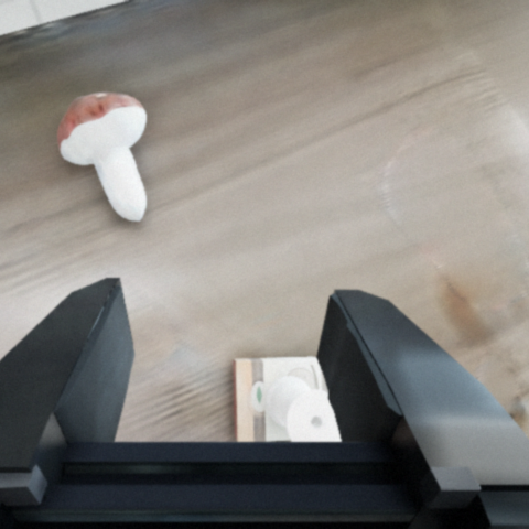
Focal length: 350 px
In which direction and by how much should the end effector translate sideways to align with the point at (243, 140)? 14 mm to the right.
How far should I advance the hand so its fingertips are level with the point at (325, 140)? 205 mm.
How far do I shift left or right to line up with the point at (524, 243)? 231 mm to the right.
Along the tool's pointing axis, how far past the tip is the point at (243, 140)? 198 mm.
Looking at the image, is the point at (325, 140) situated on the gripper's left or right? Right.
